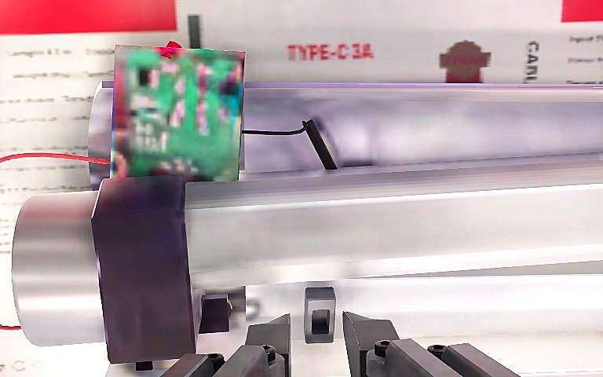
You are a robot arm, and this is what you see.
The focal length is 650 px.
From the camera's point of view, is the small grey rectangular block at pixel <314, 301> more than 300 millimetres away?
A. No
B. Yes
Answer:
A
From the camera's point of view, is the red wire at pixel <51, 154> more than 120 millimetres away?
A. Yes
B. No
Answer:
A
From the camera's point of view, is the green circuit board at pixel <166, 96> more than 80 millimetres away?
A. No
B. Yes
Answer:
B
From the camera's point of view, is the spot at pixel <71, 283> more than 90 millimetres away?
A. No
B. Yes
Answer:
B
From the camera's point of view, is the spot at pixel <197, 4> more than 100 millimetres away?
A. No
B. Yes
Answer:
B
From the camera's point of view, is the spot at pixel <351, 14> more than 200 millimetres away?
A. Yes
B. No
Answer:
A
